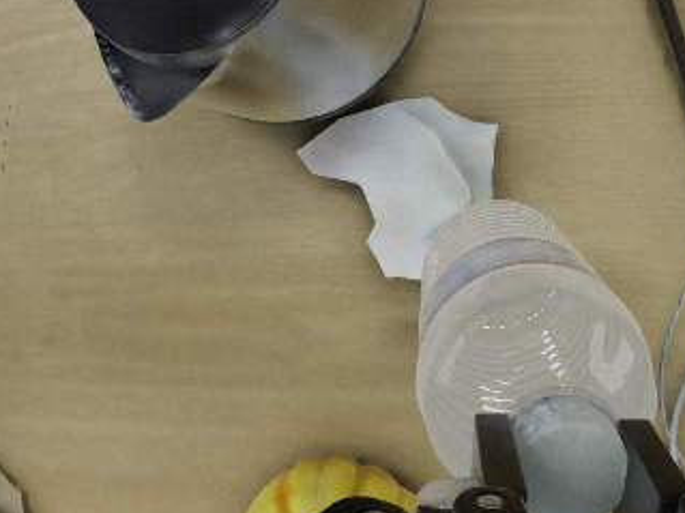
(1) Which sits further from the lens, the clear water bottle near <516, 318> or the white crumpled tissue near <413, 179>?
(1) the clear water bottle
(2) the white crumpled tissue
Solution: (2)
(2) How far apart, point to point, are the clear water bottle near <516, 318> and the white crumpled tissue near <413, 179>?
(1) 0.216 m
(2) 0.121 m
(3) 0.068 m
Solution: (1)
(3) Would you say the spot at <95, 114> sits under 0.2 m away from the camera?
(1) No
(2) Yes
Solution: (1)
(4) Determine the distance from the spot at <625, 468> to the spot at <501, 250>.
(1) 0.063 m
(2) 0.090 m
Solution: (2)
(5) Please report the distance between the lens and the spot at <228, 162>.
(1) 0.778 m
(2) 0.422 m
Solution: (2)
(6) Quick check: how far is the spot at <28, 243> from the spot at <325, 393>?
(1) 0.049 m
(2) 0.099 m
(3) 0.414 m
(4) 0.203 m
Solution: (4)
